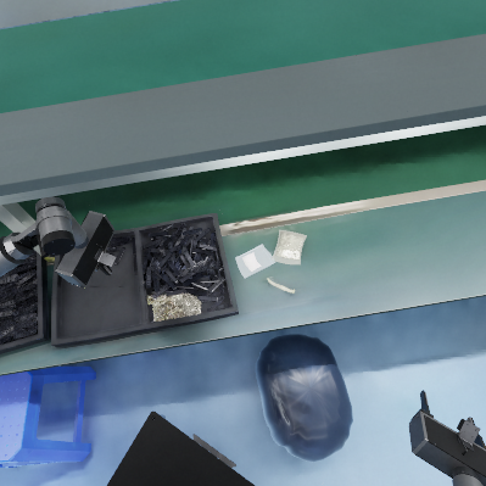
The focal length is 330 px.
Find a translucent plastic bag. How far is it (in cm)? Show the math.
Pixel: (297, 405)
Opposite edges: (263, 408), (345, 384)
Size in the image = √((345 − 263)² + (408 − 384)²) = 85 px
True size ≈ 32.4 cm
Depth = focal length × true size ÷ size in the image = 330 × 32.4 ÷ 85 = 125.8 cm
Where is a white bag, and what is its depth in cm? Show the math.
Pixel: (260, 253)
Opposite edges: (238, 268), (268, 253)
Size in the image = √((268 − 238)² + (268 − 253)²) = 34 px
True size ≈ 9.8 cm
Depth = focal length × true size ÷ size in the image = 330 × 9.8 ÷ 34 = 95.1 cm
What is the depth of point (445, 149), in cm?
107.9
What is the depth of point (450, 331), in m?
1.531
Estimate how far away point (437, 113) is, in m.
0.300
